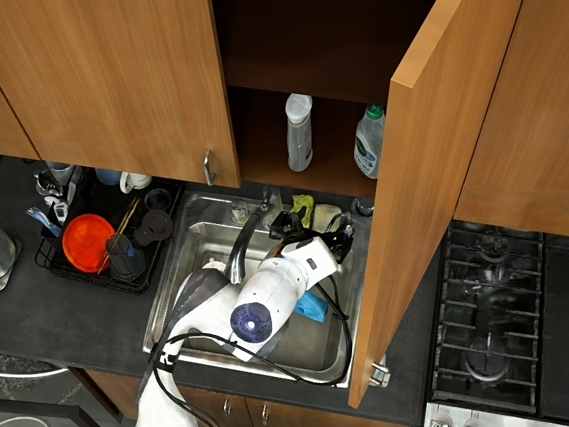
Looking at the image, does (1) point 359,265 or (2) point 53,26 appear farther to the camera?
(1) point 359,265

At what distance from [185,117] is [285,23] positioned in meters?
0.260

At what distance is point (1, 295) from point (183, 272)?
49.7 cm

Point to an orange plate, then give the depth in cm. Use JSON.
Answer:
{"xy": [79, 247], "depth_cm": 223.7}

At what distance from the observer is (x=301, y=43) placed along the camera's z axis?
1.540m

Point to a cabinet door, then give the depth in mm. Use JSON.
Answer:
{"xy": [449, 94], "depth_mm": 897}

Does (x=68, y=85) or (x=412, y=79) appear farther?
(x=68, y=85)

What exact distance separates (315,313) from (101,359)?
93.0 cm

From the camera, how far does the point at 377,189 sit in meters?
0.838

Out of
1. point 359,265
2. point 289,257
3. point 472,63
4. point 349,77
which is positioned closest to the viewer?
point 472,63

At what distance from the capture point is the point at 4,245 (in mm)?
2246

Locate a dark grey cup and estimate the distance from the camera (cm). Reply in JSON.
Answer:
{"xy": [127, 256], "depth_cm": 216.4}

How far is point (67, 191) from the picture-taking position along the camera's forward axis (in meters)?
2.284

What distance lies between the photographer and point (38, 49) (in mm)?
1496

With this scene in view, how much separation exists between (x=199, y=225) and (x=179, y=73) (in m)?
0.939

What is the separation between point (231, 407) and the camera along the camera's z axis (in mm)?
2436

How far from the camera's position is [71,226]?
7.298 feet

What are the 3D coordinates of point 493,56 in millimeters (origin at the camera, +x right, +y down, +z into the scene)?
(284, -213, 1150)

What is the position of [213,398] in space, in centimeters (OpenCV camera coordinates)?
(-19.8, 52.0, 237.3)

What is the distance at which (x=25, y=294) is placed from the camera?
7.516 feet
